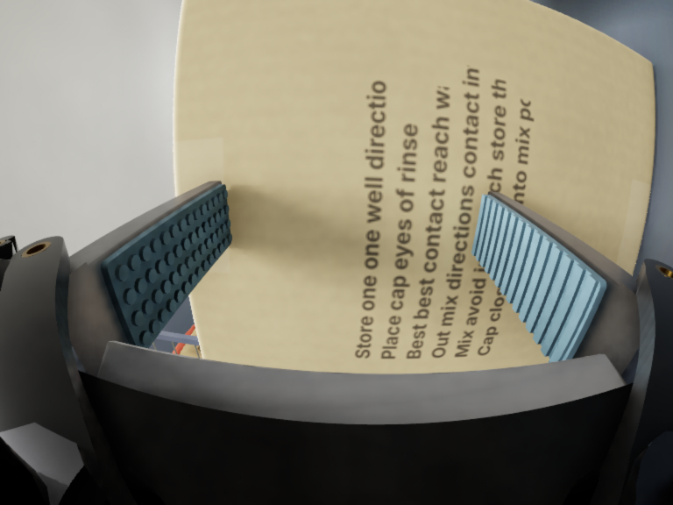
The picture puts pixel (257, 308) at a depth of 114 mm.
Depth comparison of pixel (230, 231) and pixel (204, 207): the farther is pixel (230, 231).
The distance from the camera to pixel (226, 224) is 98 mm.
